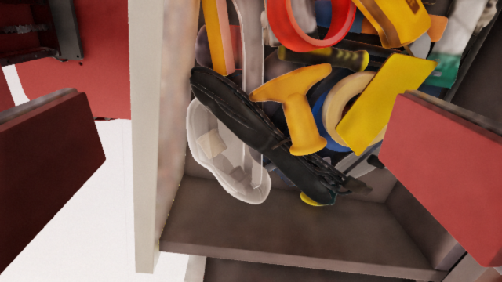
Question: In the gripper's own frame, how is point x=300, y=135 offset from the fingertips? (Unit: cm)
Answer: right 5.2, then down 6.7, then forward 12.7

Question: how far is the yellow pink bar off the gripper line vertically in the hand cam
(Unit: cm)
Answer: up 1.9

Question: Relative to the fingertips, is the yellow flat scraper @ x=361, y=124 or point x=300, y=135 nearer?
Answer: point x=300, y=135

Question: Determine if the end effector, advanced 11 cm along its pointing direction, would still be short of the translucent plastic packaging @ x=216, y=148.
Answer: yep

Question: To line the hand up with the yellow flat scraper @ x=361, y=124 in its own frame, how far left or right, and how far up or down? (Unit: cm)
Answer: right 11.0, then down 5.9

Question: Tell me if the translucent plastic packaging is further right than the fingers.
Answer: nope

